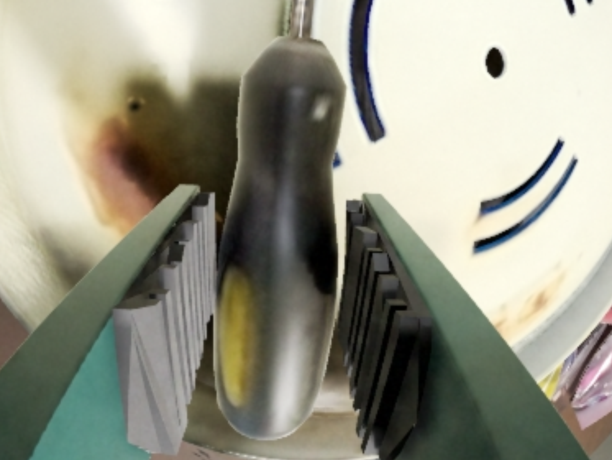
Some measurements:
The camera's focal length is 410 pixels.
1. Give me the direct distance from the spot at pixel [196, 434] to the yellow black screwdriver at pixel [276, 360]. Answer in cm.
4.9 cm
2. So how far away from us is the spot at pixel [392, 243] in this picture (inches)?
2.2 in
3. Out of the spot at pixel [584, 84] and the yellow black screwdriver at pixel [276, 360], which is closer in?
the yellow black screwdriver at pixel [276, 360]
